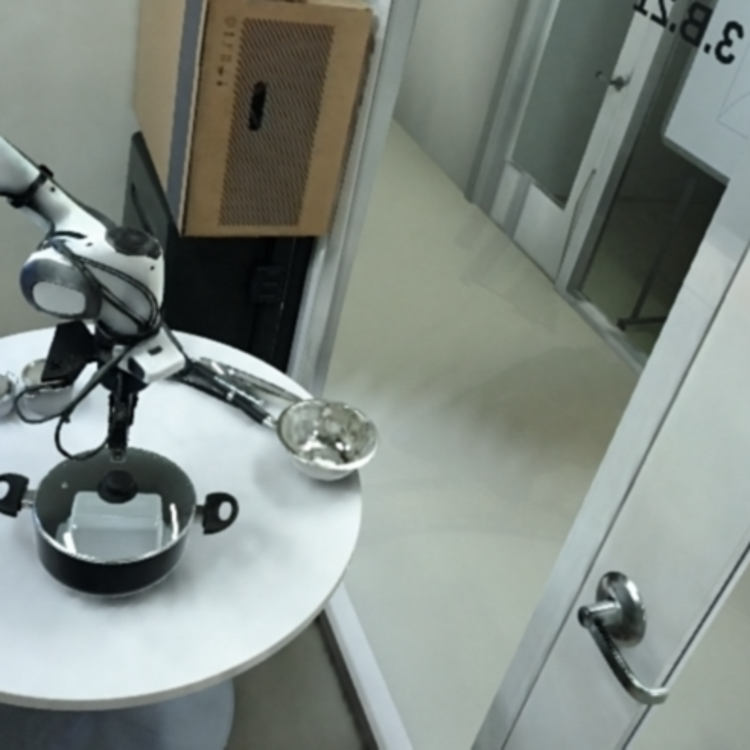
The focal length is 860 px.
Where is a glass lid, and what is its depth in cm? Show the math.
Pixel: (84, 502)
Opposite edges: (33, 505), (195, 505)
Span in pixels = 195 − 33 = 162 px
True span ≈ 24.3 cm
Depth = focal length × true span / span in pixels = 860 × 24.3 / 162 = 129.0 cm
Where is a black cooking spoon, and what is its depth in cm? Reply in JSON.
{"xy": [253, 408], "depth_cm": 173.3}
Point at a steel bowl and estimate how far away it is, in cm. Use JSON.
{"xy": [326, 435], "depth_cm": 172.7}
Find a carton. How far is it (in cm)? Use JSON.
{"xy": [265, 137], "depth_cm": 184.9}
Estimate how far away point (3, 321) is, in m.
2.72
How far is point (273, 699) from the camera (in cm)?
202.8
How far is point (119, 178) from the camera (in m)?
2.58
